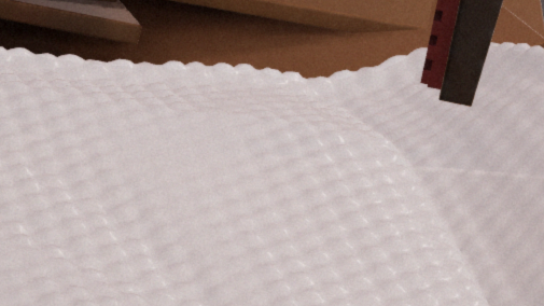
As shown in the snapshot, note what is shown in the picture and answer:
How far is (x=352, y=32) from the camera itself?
2.500m

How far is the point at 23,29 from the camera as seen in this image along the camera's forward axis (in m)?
2.521

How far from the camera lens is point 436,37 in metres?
0.519

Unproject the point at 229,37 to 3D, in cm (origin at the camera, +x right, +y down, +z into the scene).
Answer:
(-2.8, -7.8, 250.4)

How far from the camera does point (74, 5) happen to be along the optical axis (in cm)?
244.8

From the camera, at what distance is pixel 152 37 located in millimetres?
2510

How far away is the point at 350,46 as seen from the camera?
248.3 centimetres

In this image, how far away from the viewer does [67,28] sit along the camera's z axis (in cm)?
243.2

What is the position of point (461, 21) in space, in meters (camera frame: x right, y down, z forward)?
(0.026, -0.018, 0.513)

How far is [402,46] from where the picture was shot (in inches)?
97.61

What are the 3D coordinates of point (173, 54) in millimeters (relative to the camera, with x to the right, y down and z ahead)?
(-66, -66, 2487)

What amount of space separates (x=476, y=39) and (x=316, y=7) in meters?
1.979

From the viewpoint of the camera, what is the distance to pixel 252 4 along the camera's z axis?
2.486 metres
